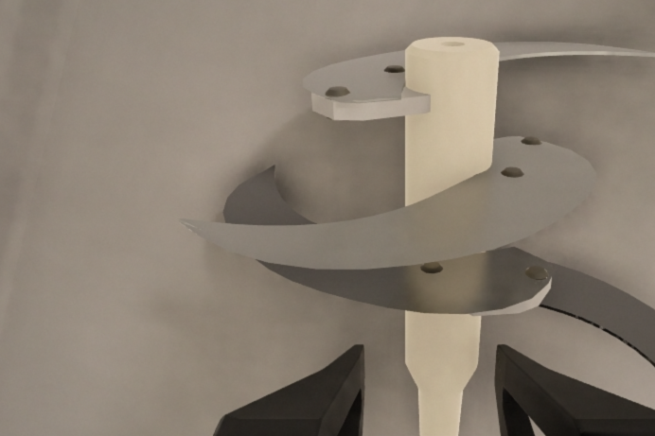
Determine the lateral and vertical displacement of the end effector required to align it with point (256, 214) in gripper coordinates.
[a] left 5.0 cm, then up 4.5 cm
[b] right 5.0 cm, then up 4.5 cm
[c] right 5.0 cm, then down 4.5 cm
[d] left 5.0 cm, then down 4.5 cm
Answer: a
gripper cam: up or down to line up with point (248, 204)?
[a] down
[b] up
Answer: b
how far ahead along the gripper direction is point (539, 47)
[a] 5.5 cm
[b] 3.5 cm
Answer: b
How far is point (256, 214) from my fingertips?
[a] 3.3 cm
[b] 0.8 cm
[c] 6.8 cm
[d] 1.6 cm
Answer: c
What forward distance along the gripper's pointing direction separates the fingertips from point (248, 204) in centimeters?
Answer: 1.3 cm
